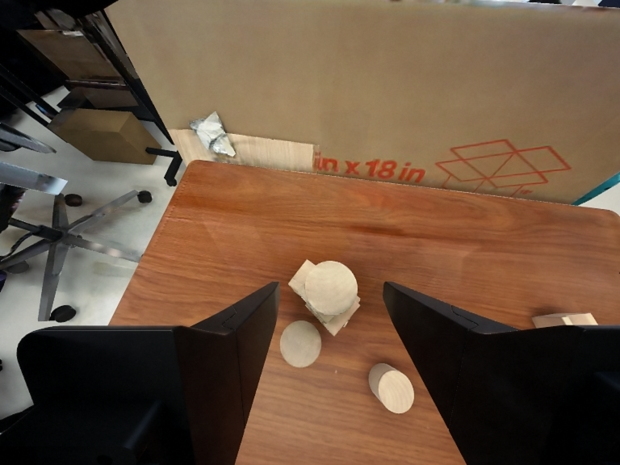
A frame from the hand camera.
The distance from the office chair near (10, 187) to the small wooden cylinder near (390, 389) is 48 inches.
Measured from the camera, the closer of the point at (265, 455) and the office chair near (10, 187) is the point at (265, 455).
When the crumpled wrapper near (207, 128) and the small wooden cylinder near (390, 389) are compared by distance to the camera, the closer is the small wooden cylinder.
